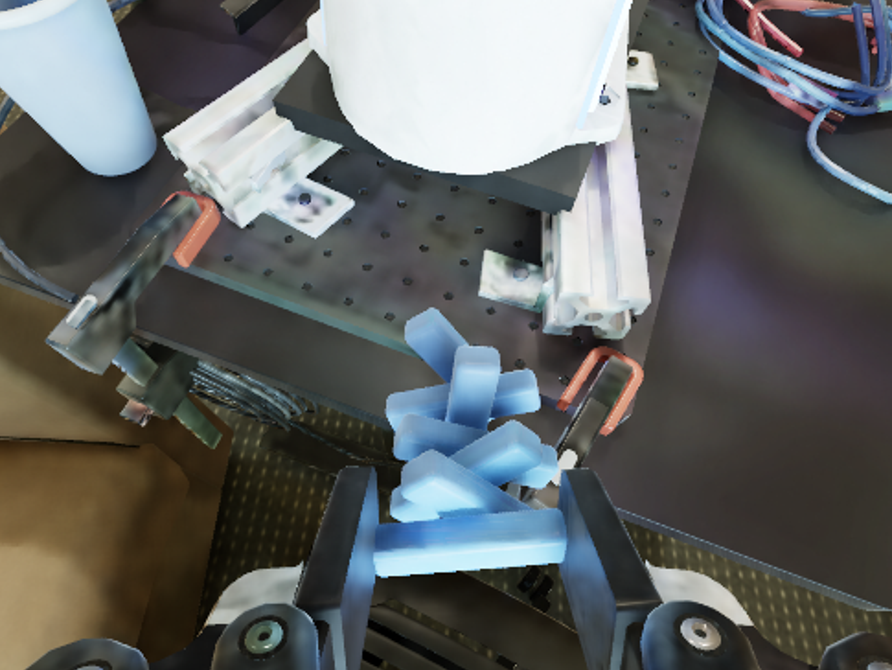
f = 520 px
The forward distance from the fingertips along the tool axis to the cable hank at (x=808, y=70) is 31.9 cm.
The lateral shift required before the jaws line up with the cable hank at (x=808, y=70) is 25.0 cm to the right.
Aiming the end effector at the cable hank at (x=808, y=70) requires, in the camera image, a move up.
